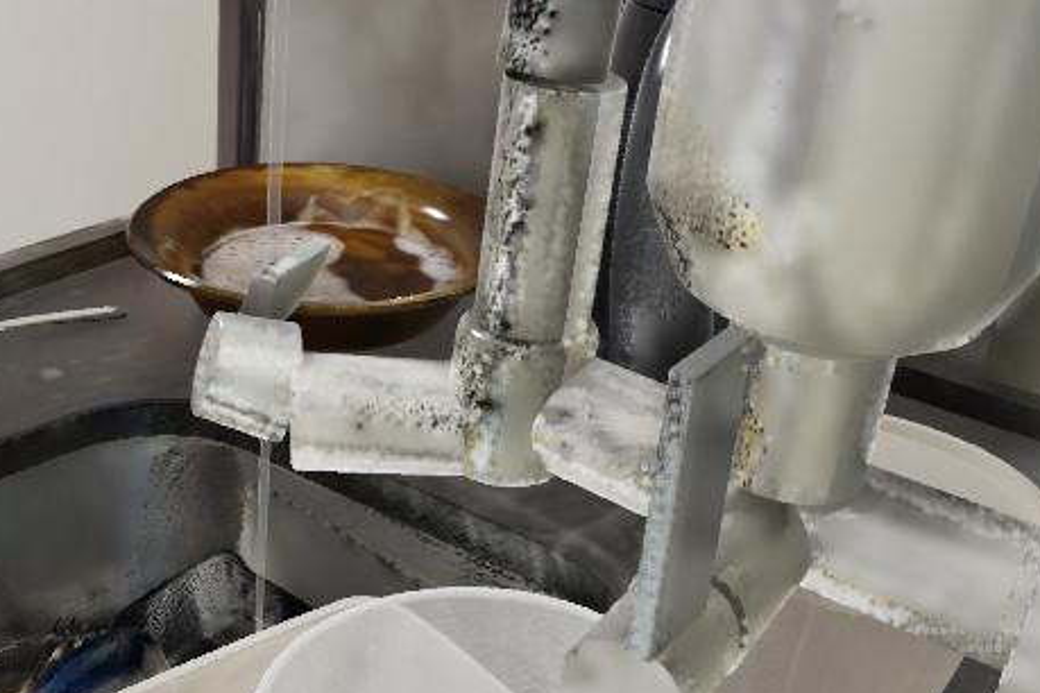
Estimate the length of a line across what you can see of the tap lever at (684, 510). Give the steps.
Actual size ~ 4.4 cm
Edges: (660, 653), (714, 337)
Size in pixels = sqrt((714 - 660)**2 + (653 - 337)**2) = 321 px
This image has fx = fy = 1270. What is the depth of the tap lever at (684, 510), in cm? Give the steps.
Depth = focal length * actual size / size in pixels = 1270 * 4.4 / 321 = 17.4 cm
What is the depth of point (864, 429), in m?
0.201
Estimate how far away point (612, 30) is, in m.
0.219
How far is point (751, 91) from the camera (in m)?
0.168
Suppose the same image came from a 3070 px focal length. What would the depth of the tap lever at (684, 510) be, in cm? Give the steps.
Depth = focal length * actual size / size in pixels = 3070 * 4.4 / 321 = 42.1 cm
